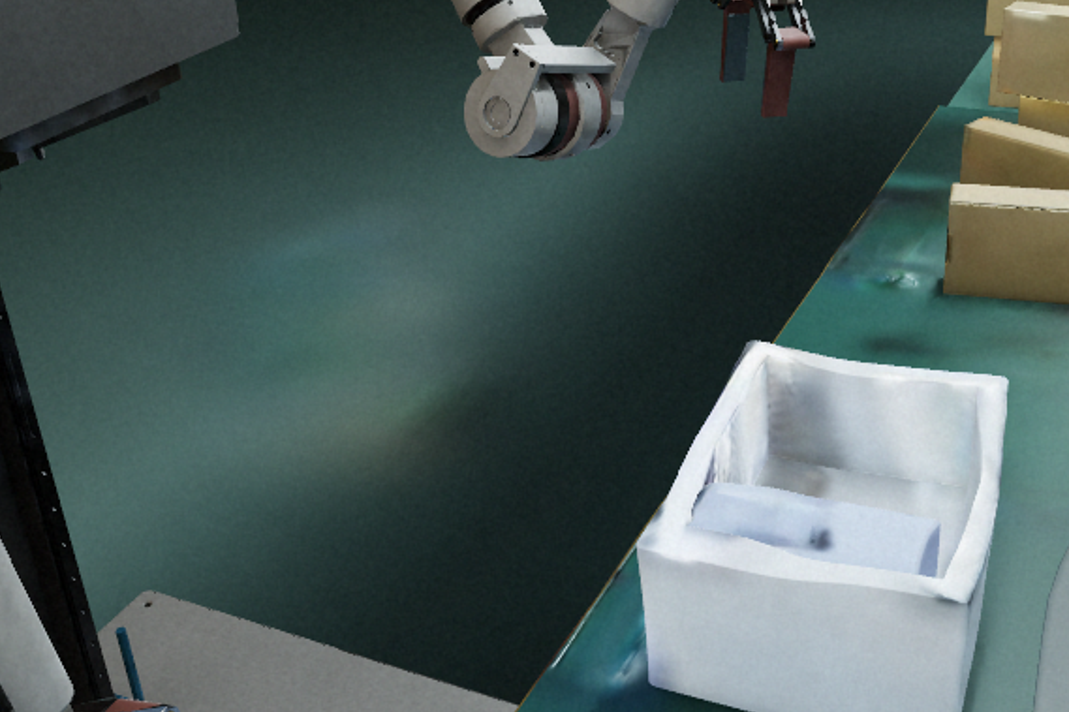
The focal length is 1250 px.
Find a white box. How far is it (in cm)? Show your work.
Pixel: (754, 645)
Edge pixels: (652, 518), (986, 570)
Size in pixels = sqrt((986 - 652)^2 + (570 - 518)^2) = 338 px
Real size: about 20.8 cm
Distance from the camera = focal length * real size / size in pixels = 1250 * 20.8 / 338 = 76.9 cm
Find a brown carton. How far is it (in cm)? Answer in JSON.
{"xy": [1049, 42], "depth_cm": 151.2}
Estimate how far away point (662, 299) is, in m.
2.963
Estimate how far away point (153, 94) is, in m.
0.878
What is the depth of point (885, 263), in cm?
140.1
